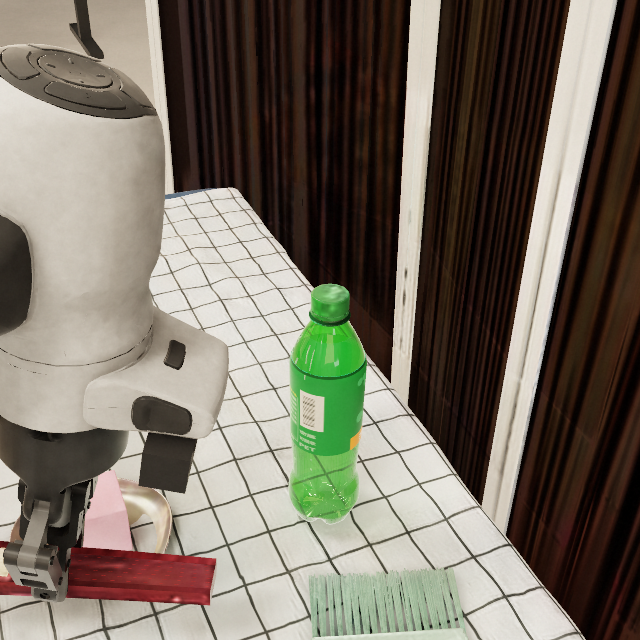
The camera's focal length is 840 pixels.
How far from the spot at (224, 26) is the green plastic bottle @ (319, 462), in inches? No need to be exact. Just the number. Answer: 36
How far from the green brush @ (360, 589) is the spot at (512, 528), in inches? No need to be exact. Just the number. Answer: 23
How far from the spot at (340, 535) is the spot at (569, 232), in inches? No need to be exact. Just the number. Answer: 18
How far from the spot at (424, 334) is the spot at (290, 167), in inches? No need to be exact. Just the number. Answer: 16
is the green brush @ (360, 589) nearer to camera compared to the spot at (87, 380)
True or false? Answer: false
Give me the range from the camera to the green plastic bottle @ (319, 462). Measure in inches. No need to be exact. Just the number. Answer: 27
